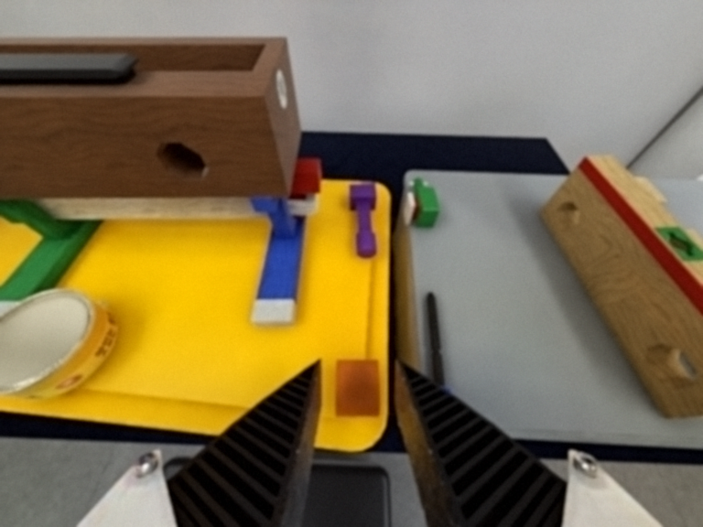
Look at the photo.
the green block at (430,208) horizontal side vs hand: Right.
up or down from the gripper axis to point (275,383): Down.
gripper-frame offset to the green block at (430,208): Right by 2.9 inches / up by 4.3 inches / forward by 4.7 inches.
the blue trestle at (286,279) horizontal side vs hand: Left.
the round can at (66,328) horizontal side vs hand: Left.
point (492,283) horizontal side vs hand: Right.
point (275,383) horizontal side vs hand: Left.
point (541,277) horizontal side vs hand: Right.
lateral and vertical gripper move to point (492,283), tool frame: Right by 5.0 inches / up by 1.5 inches.
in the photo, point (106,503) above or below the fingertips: Below.
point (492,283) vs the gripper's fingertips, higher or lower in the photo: Higher.
